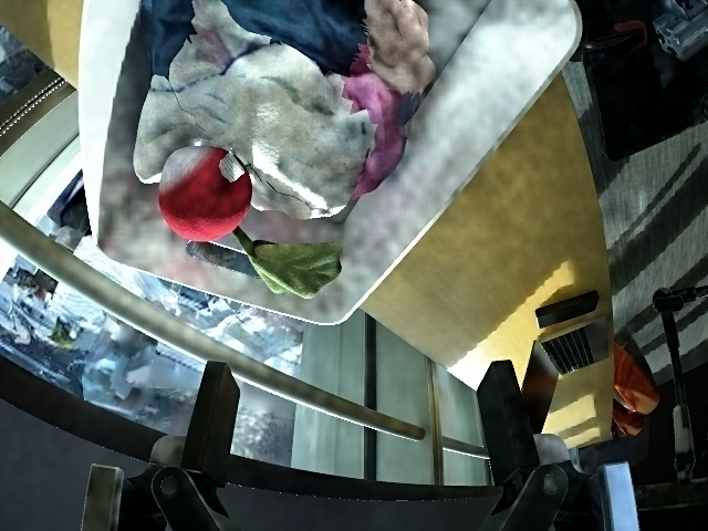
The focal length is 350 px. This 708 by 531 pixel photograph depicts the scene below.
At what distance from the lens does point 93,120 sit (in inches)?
8.08

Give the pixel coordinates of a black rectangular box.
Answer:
(544, 318)

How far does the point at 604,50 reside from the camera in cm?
22.4

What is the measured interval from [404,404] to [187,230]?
803mm

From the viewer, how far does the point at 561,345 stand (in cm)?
76.1

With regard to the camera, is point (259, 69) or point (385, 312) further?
point (385, 312)

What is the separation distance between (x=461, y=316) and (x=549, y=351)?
0.323 m

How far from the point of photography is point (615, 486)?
0.203 ft

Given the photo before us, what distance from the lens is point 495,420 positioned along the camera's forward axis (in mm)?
98

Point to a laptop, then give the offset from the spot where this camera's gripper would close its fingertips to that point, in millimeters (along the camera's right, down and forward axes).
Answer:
(539, 387), offset (486, 293, 674)

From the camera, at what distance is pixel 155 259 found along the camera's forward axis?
338 millimetres

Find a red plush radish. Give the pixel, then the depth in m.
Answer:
(217, 185), 0.218 m

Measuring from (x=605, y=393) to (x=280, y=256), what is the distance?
5.138 feet

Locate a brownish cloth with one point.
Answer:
(404,47)

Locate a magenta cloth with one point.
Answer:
(378, 101)

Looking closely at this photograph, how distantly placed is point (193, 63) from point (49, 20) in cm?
29.9

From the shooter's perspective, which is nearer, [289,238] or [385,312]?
[289,238]

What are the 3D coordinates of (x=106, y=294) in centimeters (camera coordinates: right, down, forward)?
(-29.0, 3.4, 33.9)

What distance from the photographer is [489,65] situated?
0.235 m

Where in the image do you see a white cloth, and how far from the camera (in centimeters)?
(270, 83), 19.5 centimeters

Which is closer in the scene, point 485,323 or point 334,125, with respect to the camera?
point 334,125

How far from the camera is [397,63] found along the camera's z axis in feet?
0.865

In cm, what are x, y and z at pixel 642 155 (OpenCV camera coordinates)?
(125.4, -47.9, 110.8)
